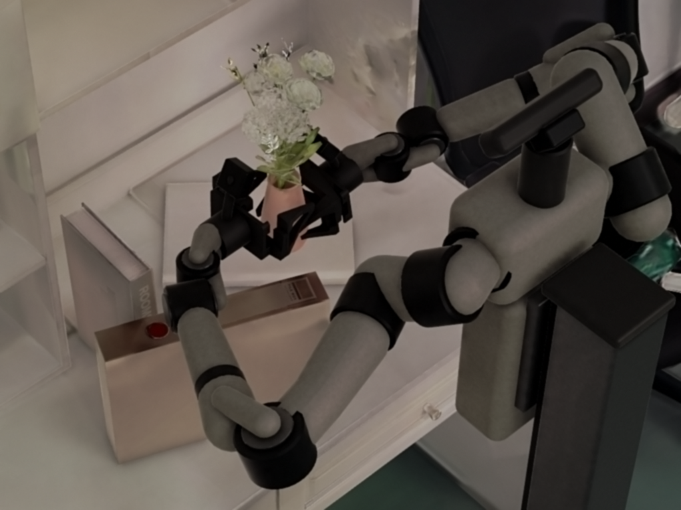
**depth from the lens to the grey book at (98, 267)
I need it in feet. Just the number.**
8.8

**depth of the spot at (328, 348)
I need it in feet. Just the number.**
7.5

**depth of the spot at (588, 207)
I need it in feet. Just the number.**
7.7

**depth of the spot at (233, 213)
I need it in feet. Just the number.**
8.3

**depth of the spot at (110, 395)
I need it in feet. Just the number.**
8.5

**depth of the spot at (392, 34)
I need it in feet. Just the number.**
9.9

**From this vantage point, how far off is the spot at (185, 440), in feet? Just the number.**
9.0

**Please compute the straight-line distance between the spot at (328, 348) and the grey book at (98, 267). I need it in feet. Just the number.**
1.7

